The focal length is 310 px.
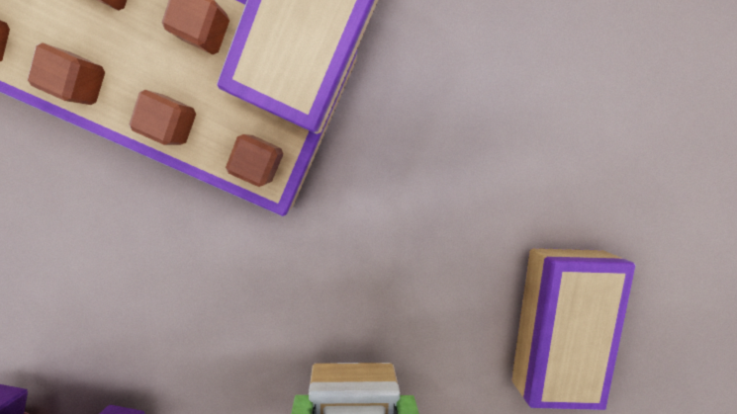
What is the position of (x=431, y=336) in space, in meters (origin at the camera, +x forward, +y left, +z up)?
(0.142, -0.027, -0.057)

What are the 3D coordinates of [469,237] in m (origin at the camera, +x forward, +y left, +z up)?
(0.134, -0.041, -0.013)

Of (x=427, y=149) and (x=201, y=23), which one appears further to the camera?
(x=427, y=149)

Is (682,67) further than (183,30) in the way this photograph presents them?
Yes

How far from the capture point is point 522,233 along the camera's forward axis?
135 mm

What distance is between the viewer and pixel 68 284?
0.409 ft

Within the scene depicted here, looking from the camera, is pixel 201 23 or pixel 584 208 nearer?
pixel 201 23

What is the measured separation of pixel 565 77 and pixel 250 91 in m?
0.115

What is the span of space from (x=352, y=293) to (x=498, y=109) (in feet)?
0.313

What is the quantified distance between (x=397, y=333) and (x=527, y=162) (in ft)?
0.296

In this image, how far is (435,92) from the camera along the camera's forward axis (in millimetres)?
121

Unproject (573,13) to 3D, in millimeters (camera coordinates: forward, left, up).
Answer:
(120, -74, 71)

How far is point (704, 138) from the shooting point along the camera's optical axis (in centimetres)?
13.3

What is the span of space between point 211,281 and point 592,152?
0.165 m

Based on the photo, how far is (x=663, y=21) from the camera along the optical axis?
4.83 inches

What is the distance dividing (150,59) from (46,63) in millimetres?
27

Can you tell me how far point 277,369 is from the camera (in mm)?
139

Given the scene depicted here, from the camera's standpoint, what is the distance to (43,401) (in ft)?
0.441

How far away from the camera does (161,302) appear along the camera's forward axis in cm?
12.9

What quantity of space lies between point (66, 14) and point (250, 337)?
0.135m

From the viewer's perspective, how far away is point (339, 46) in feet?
0.280
